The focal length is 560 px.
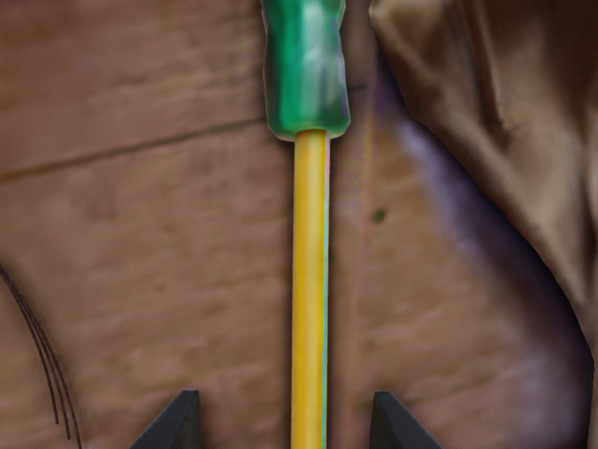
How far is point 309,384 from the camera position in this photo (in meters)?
0.10

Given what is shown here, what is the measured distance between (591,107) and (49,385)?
120 millimetres

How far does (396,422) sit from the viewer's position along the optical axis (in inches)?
3.53

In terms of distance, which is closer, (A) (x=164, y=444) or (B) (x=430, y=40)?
(A) (x=164, y=444)

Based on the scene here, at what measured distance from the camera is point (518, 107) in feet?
0.36

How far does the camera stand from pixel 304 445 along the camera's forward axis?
104 mm

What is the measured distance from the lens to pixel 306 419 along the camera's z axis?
0.10 meters

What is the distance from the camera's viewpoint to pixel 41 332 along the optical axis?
0.11 meters

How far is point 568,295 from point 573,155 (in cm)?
2.9

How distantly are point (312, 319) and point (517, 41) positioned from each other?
0.229 feet

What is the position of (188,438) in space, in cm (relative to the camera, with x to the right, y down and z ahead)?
(-1.8, 3.5, 9.3)

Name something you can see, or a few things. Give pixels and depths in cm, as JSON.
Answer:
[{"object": "screwdriver", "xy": [302, 44], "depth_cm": 11.0}]

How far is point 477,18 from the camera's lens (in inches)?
4.31

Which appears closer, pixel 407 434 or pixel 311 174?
pixel 407 434

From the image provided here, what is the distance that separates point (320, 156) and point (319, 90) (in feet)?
0.04

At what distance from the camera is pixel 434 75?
0.11 m

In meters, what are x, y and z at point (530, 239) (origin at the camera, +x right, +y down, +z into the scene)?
(0.044, 0.003, 0.106)
